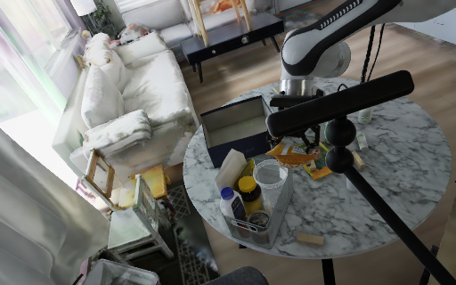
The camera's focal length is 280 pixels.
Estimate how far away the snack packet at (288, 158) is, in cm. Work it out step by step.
Physical size ≈ 6.6 cm
Endpoints: (284, 167), (295, 146)
Size in the image = √((295 - 284)² + (167 - 146)²) = 24 px
Distance = focal length × physical size / size in the image = 280 × 6.6 / 24 = 77.0 cm
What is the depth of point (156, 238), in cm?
158.5
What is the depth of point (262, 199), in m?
0.878
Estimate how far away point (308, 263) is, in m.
1.519
